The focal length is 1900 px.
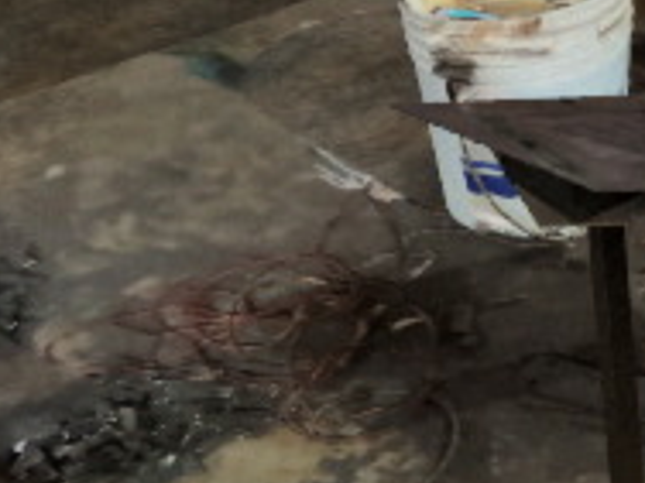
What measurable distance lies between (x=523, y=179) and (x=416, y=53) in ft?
3.301

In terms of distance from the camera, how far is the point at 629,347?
1980 millimetres

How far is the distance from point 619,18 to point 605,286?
0.897 meters

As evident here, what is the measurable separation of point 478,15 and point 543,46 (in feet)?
0.871

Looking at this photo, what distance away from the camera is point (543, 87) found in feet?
8.902

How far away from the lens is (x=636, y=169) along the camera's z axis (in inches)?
67.53

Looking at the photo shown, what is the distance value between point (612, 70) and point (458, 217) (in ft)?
1.121

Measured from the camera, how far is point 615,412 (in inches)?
79.28

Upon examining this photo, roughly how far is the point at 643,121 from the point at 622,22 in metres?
0.934

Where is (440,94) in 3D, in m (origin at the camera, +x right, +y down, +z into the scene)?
(0.174, -0.216, 2.786)

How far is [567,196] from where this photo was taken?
5.737 ft

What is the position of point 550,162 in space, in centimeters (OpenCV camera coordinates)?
(20.4, -7.1, 170.4)

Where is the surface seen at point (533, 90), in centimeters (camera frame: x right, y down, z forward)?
(30.2, -21.6, 271.5)

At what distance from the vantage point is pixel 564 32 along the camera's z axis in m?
2.674

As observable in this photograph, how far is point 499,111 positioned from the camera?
1828 millimetres

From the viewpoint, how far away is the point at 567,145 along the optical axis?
175.5 cm

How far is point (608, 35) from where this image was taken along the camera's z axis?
272.1 centimetres
